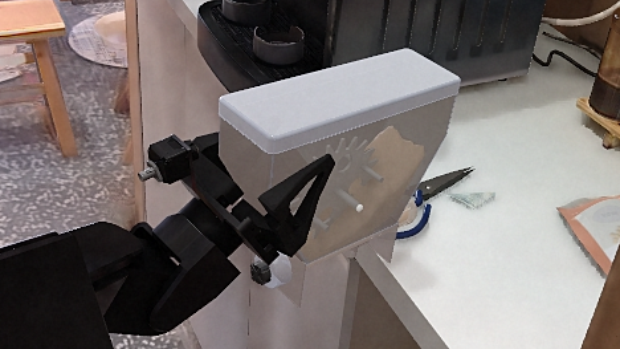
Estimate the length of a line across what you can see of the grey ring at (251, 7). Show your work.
True size ≈ 7.0 cm
Edge pixels: (222, 10), (269, 10)
Apparent size = 269 − 222 = 47 px
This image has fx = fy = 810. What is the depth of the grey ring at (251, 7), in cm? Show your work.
Depth = focal length × true size / apparent size = 810 × 7.0 / 47 = 120.6 cm
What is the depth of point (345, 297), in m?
1.025
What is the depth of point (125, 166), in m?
2.515
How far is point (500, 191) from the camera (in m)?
1.048
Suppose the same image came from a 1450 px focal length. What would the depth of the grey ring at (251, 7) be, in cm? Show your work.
Depth = focal length × true size / apparent size = 1450 × 7.0 / 47 = 216.0 cm
